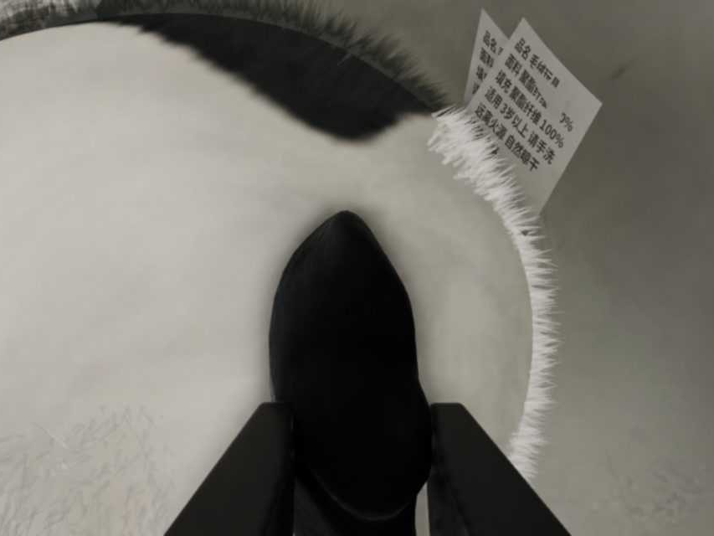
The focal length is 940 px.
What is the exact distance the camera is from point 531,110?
17.0 centimetres

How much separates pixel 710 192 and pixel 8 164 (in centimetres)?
30.6

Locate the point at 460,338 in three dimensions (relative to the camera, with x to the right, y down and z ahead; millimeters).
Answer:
(15, 10, 136)

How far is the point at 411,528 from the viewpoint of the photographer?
11.7 centimetres

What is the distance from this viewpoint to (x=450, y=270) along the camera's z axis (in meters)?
0.132

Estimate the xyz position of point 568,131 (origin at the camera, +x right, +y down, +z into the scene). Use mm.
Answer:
(37, -24, 164)

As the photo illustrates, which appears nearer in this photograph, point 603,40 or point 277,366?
point 277,366

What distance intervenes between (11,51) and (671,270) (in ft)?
0.989

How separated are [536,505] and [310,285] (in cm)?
3.7

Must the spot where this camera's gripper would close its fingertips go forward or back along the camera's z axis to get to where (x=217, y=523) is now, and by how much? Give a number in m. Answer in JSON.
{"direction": "back", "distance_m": 0.028}

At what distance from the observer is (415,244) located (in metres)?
0.127

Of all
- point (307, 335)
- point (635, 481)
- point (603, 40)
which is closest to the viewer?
point (307, 335)

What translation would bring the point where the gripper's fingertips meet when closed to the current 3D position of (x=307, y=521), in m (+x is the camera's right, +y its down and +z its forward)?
(-0.005, 0.012, 0.002)

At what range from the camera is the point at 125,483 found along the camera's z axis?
125 millimetres

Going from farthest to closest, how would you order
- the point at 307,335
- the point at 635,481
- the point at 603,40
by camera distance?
the point at 635,481
the point at 603,40
the point at 307,335

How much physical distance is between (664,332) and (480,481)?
12.16 inches

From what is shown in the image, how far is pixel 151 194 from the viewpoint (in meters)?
0.121

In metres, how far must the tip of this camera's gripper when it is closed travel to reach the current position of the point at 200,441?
0.021

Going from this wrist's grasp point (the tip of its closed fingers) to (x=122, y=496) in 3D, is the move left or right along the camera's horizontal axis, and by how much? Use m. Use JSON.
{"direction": "left", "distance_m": 0.031}

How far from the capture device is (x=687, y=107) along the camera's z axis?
0.364 meters

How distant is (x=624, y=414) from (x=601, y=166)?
0.350ft

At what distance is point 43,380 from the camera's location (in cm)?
12.1

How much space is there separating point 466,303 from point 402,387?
1.14 inches

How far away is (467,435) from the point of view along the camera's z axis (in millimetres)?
109

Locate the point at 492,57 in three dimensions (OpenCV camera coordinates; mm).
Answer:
(25, -39, 176)

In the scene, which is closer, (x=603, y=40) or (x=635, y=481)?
(x=603, y=40)

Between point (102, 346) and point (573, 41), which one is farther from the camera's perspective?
point (573, 41)
